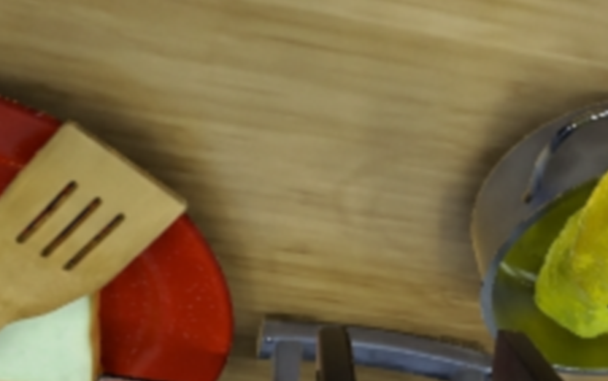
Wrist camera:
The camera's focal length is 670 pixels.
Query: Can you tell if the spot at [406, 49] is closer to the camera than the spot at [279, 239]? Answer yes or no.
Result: yes
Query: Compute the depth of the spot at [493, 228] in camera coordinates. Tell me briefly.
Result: Somewhere near 276 mm.
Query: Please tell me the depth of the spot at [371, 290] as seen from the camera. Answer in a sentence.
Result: It's 351 mm away.
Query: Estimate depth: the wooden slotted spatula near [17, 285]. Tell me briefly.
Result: Close to 304 mm.
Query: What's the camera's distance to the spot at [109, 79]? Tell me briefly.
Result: Around 277 mm.
